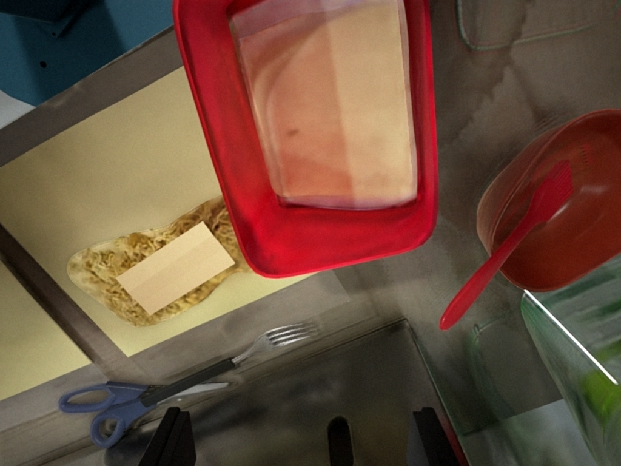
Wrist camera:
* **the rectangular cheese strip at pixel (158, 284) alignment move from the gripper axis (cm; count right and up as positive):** -13.7, -6.0
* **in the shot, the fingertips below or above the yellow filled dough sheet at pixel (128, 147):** below
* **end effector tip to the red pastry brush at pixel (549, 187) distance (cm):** 28.9
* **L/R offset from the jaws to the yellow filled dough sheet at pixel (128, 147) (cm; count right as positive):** -14.7
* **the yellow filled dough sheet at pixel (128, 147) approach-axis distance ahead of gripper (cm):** 21.8
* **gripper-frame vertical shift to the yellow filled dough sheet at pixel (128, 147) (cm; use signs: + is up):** 6.3
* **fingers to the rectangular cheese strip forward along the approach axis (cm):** 20.8
